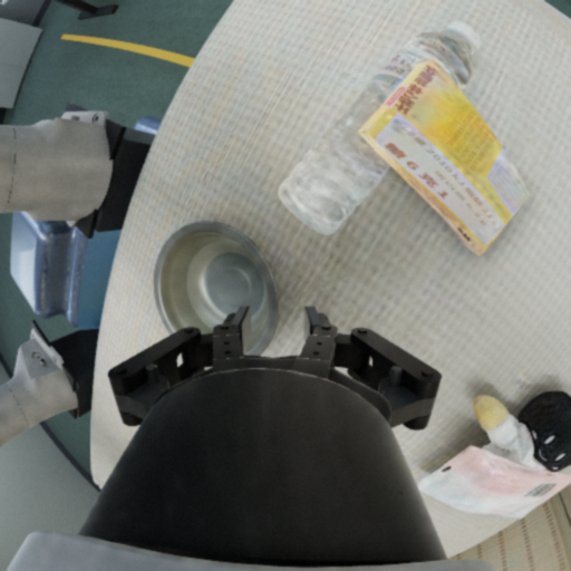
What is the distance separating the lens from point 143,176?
1.006 feet

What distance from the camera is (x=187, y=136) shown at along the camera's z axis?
0.904ft

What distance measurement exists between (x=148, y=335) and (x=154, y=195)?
0.18 m

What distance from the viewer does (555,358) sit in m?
0.20

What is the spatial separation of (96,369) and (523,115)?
688 millimetres

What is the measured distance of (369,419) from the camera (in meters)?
0.05

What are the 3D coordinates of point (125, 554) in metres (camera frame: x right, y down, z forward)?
(-0.014, 0.024, 0.015)

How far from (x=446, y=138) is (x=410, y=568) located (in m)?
0.20

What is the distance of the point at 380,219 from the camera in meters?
0.23

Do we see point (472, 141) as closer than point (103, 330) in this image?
Yes

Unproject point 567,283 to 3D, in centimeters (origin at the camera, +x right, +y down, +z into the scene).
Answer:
(26.2, -0.2, 18.0)

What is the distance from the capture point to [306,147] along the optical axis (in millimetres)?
240

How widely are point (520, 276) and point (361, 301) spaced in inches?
5.97

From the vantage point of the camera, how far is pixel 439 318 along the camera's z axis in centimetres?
23.2

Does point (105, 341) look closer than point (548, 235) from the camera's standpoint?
No

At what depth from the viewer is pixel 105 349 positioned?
40.7 cm

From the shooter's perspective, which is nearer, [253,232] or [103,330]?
[253,232]
